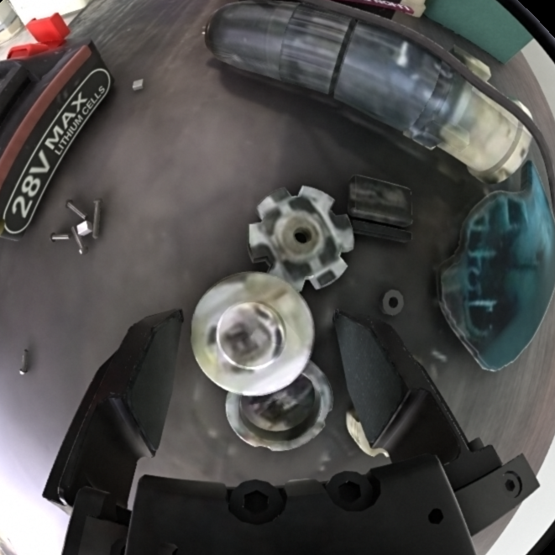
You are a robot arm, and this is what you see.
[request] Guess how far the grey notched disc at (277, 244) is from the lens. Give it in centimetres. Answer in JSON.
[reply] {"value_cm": 9.8}
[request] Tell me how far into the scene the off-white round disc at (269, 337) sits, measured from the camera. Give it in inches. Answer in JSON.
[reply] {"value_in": 3.6}
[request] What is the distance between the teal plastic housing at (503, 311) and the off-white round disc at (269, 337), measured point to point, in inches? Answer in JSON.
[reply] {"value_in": 4.3}
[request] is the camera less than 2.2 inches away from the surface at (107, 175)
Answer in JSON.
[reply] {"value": false}
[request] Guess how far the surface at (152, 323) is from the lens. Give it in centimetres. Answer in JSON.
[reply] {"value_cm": 7.1}
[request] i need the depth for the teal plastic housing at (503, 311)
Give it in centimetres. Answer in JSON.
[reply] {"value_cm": 9.2}
